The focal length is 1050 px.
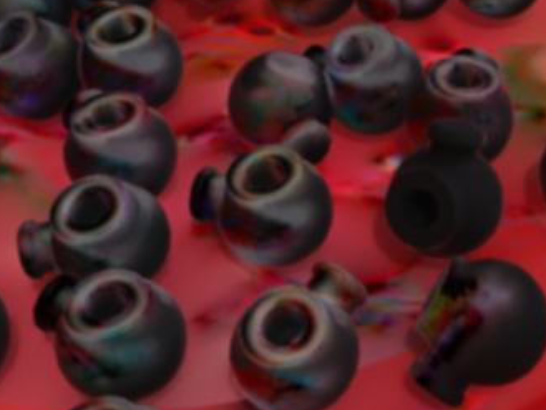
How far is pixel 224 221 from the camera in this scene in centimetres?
14.7

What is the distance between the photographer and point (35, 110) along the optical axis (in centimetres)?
17.3

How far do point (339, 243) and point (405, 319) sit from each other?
0.054ft

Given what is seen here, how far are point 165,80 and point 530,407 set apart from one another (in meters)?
0.076

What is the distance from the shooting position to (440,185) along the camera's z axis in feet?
0.454

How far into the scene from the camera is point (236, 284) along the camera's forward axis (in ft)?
0.502

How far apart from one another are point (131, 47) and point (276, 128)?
1.02 inches

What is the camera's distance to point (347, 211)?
159mm

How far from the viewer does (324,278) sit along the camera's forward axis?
0.136 metres

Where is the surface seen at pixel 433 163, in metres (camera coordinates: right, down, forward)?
(0.022, -0.006, 0.141)

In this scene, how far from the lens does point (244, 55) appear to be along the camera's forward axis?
0.602 ft

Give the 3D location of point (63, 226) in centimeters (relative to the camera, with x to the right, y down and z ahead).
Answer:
(-2.7, 0.3, 14.5)

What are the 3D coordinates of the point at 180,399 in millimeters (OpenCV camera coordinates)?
(-12, 26, 143)

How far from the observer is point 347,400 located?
14.0 cm

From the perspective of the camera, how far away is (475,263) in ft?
0.437
